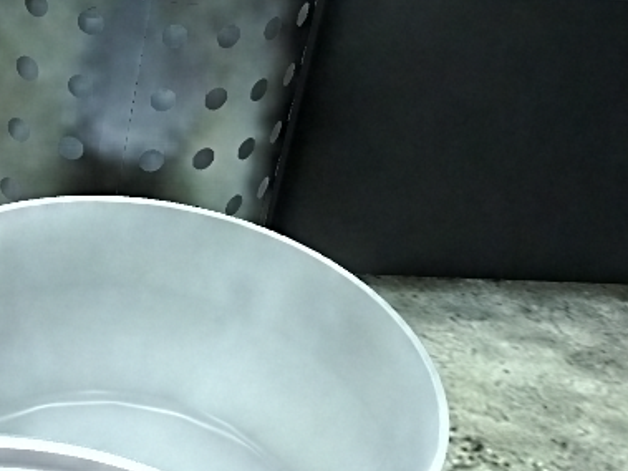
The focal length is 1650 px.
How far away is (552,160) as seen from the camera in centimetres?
58.7

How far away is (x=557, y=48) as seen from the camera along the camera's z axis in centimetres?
56.1

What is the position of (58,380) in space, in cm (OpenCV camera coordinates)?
(-7.6, 4.3, 49.5)

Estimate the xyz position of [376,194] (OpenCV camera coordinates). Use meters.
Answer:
(0.022, -0.014, 0.577)

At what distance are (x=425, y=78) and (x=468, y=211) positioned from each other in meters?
0.060

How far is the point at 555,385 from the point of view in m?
0.567

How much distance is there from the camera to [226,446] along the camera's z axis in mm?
496

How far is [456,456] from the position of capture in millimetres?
523

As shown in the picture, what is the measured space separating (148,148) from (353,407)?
0.099 meters

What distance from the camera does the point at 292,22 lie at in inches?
19.87

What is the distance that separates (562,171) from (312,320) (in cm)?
14.4

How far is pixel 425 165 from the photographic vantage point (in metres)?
0.575

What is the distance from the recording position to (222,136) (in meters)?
0.507

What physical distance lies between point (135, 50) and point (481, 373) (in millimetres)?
171

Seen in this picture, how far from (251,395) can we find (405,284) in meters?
0.116

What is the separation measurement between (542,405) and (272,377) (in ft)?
0.350

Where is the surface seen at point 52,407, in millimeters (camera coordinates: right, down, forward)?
(-78, 51, 492)

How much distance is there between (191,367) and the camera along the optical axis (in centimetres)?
50.4
